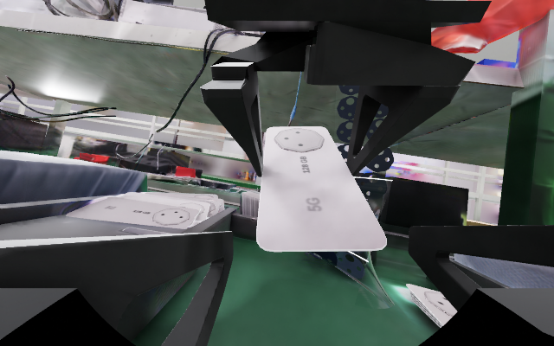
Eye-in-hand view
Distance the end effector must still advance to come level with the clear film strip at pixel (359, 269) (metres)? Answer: 0.119 metres.
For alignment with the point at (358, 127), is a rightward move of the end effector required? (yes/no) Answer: Yes.
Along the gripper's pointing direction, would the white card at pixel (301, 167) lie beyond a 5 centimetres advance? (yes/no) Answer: Yes.
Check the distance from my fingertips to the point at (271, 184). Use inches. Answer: 2.4 inches.
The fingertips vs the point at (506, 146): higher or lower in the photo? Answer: Lower.
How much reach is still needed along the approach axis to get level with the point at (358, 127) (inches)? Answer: 2.1 inches.
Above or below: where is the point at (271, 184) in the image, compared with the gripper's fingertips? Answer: Above.
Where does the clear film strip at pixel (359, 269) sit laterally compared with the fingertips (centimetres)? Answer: 8.0 centimetres right.
